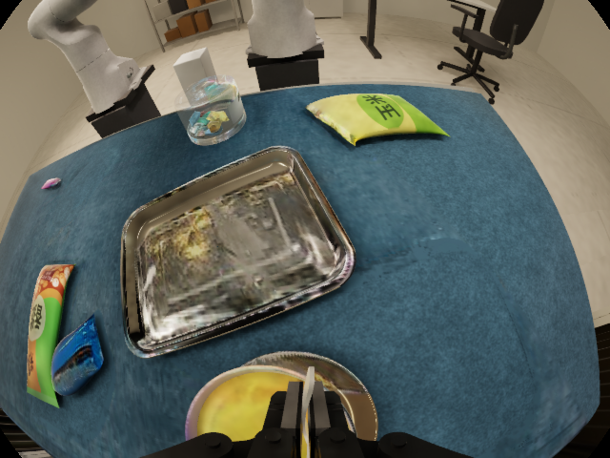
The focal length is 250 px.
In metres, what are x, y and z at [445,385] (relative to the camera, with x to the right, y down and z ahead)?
(0.131, 0.146, 0.177)

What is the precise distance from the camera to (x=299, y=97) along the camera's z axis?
386mm

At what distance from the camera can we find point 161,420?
0.571 feet

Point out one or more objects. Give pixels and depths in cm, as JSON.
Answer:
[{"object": "clear plastic jar", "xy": [207, 97], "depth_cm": 30.0}, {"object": "silver tray", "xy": [172, 239], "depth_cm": 27.2}, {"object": "blue snack bag", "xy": [81, 354], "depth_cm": 18.2}, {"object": "yellow green snack bag", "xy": [393, 115], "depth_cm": 30.5}]

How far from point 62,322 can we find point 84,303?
6.3cm

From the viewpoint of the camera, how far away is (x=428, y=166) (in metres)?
0.30

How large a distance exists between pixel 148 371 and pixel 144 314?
2.55 inches

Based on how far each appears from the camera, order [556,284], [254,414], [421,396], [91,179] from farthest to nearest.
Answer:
1. [91,179]
2. [556,284]
3. [421,396]
4. [254,414]

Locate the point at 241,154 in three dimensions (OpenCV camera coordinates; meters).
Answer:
(-0.088, -0.104, 0.329)

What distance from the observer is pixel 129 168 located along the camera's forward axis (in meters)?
0.35

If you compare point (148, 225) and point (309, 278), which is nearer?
point (309, 278)

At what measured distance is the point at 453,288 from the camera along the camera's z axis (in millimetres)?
221

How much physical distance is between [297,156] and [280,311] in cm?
17.9

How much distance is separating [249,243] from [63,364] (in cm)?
29.2

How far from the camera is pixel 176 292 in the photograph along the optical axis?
0.790 feet

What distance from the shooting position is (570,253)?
214 millimetres

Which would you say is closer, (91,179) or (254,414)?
(254,414)

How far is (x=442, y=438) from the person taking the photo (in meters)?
0.15
